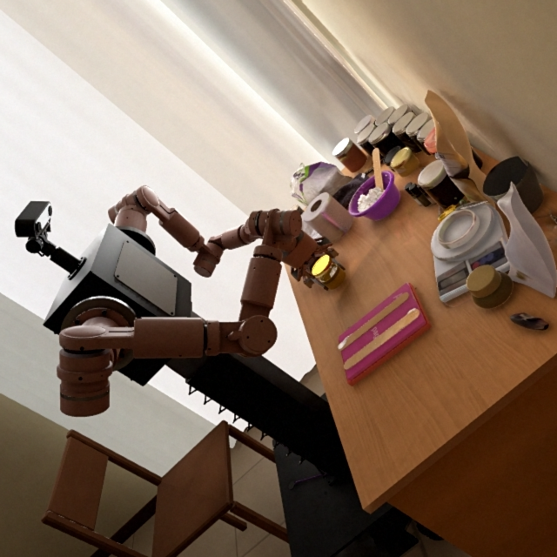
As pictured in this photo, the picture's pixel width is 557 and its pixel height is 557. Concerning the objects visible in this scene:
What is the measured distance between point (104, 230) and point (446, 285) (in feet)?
2.79

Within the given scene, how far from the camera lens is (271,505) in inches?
91.92

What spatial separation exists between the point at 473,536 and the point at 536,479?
0.545ft

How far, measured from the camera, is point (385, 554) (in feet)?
5.22

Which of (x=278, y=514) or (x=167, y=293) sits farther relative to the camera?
(x=278, y=514)

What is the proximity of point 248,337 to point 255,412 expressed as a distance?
61.3 cm

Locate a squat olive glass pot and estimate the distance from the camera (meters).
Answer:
(506,284), 0.983 meters

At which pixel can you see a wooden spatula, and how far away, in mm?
(386, 335), 1151 mm

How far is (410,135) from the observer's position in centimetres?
149.2

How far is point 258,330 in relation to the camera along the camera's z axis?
3.206 ft

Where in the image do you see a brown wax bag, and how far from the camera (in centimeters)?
(454, 150), 112.4 centimeters

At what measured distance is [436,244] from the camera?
1.20 metres

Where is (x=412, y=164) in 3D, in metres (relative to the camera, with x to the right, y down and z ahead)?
(0.372, -0.314, 1.531)

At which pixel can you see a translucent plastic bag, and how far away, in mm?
(525, 237), 893 mm

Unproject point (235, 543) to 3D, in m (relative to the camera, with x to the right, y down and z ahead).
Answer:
(-0.184, 1.130, 2.360)

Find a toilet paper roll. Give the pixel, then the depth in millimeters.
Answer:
(333, 217), 1597 millimeters

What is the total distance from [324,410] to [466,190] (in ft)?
2.57

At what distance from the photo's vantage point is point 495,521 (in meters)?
1.04

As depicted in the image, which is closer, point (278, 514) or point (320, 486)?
point (320, 486)

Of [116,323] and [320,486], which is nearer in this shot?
[116,323]

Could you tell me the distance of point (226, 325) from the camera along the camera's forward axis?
1.02 metres

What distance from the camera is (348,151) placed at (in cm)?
178.9
